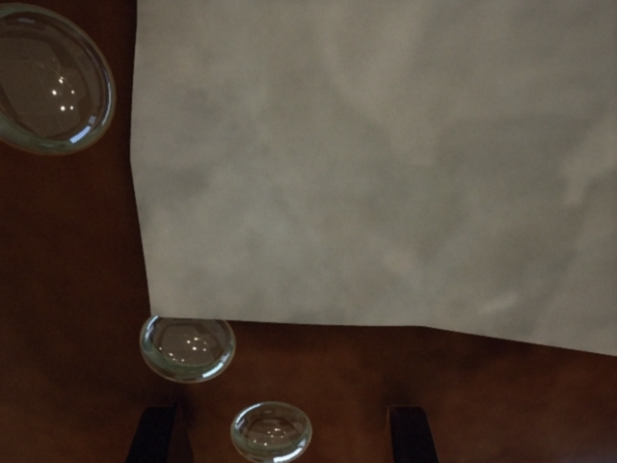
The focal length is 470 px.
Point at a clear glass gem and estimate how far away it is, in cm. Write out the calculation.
Position in the image: (267, 425)
Endpoints: (230, 432), (312, 432)
Size in pixels = 312 - 230 = 82 px
Real size ≈ 1.8 cm
Distance = focal length × real size / size in pixels = 470 × 1.8 / 82 = 10.3 cm
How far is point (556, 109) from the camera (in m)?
0.068
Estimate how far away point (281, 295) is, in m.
0.081
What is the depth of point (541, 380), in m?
0.103
